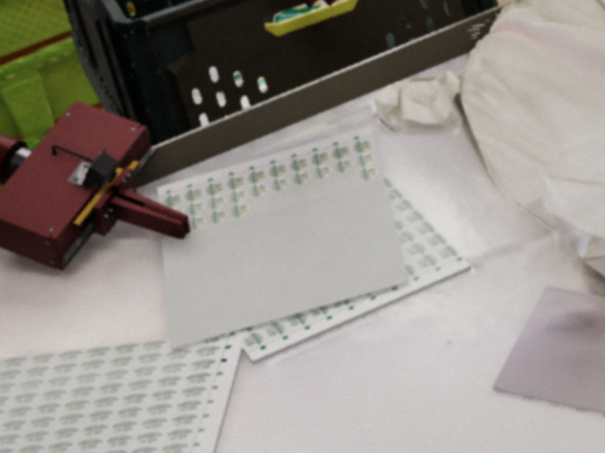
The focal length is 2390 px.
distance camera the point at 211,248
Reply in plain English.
About 2.2 m.
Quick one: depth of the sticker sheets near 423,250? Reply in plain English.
Looks like 2.1 m.
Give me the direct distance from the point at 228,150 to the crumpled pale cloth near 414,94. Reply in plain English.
roughly 0.2 m
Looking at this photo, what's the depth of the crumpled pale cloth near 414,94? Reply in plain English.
The camera is 2.3 m from the crumpled pale cloth near 414,94.
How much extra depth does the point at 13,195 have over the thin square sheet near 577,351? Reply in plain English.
0.3 m more distance.
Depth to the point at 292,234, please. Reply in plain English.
2.2 m, roughly.
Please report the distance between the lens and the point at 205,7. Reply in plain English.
It's roughly 2.4 m from the lens.
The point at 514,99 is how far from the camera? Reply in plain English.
Around 2.2 m.
